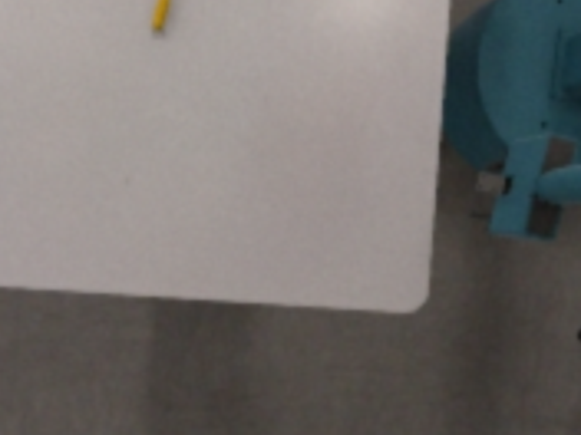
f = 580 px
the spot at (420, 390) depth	178.1 cm
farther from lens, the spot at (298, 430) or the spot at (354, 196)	The spot at (298, 430)
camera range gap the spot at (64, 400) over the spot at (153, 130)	62.2 cm
